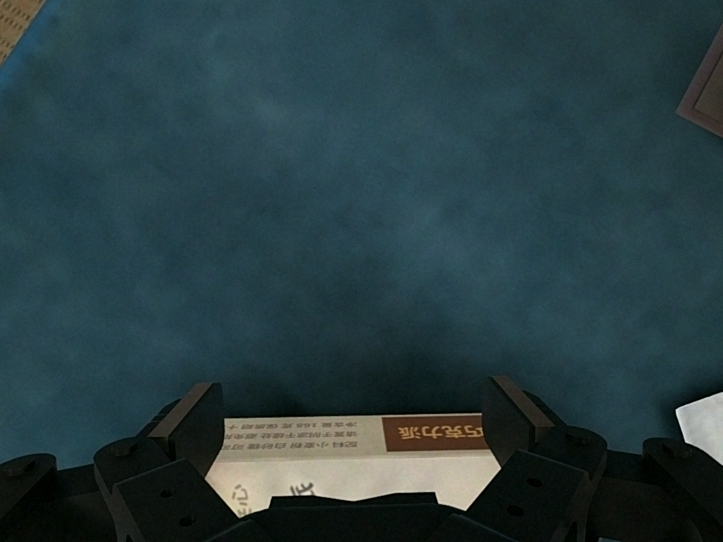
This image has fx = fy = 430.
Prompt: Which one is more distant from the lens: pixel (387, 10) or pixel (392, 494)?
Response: pixel (387, 10)

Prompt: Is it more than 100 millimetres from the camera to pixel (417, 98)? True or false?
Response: true

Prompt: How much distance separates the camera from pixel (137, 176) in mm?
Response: 177 millimetres

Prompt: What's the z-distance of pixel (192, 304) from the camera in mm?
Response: 184 millimetres

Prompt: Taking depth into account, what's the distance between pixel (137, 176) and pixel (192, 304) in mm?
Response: 57 millimetres

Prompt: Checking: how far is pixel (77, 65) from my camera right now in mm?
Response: 171 millimetres

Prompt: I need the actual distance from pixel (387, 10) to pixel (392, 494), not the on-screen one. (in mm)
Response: 171 millimetres

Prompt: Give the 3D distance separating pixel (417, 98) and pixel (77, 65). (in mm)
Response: 136 millimetres

